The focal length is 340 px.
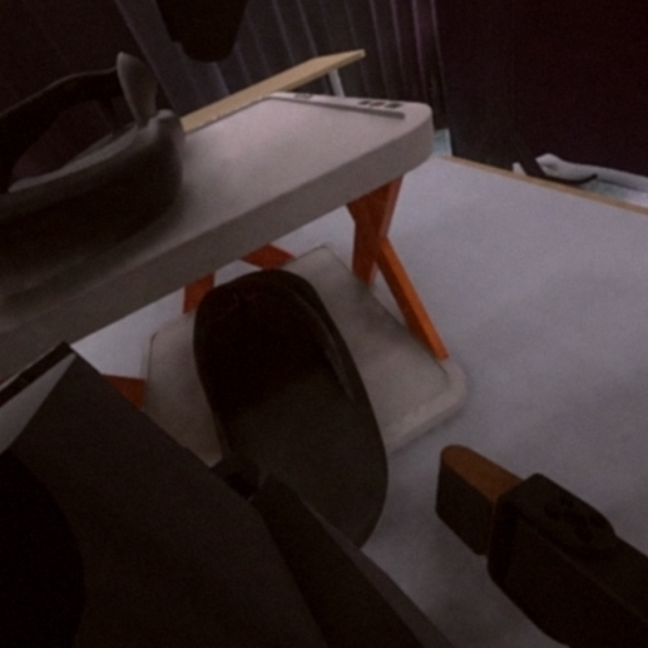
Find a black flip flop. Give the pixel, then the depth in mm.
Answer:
(109,177), 97 mm

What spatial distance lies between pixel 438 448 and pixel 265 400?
0.112 metres

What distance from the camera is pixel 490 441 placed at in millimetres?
200

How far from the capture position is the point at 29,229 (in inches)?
3.48

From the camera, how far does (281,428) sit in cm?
21.0

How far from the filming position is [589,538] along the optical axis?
0.096m

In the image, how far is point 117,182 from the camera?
98 millimetres

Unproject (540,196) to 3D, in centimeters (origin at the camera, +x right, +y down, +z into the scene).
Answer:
(22.9, -13.6, 33.9)

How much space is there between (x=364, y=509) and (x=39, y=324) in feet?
0.483

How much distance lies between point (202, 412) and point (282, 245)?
0.839ft

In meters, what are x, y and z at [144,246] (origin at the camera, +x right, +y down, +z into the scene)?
(-0.062, -0.027, 0.115)

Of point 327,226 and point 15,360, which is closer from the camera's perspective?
point 15,360

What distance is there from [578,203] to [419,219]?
0.153 meters

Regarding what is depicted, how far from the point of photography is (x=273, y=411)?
22.1cm

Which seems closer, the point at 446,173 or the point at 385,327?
the point at 385,327

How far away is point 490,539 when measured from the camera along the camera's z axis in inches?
4.75

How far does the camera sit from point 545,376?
0.701 ft

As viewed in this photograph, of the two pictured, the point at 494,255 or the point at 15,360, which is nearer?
the point at 15,360
